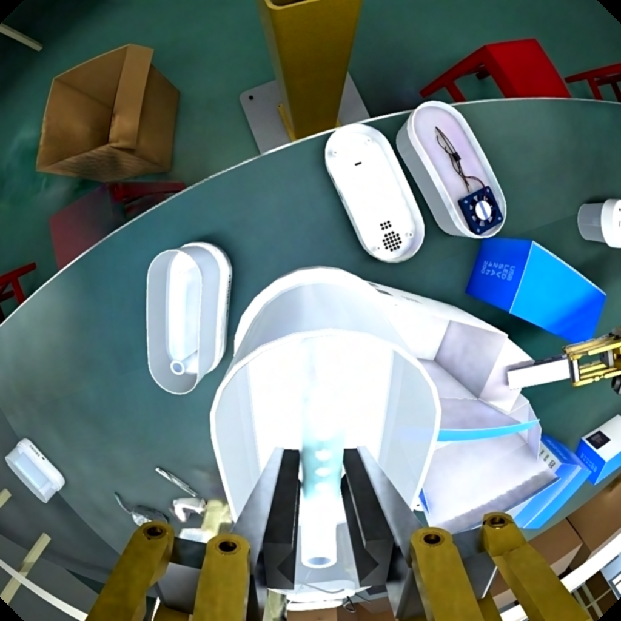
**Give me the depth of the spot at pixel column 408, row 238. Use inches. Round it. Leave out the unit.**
14

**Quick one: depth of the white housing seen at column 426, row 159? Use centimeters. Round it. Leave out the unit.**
27

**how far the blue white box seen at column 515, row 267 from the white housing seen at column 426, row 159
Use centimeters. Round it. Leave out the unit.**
16

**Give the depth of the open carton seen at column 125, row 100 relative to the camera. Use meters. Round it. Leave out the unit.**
0.59

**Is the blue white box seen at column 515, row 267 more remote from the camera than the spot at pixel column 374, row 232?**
no

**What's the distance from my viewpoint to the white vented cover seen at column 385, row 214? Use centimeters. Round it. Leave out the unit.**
35

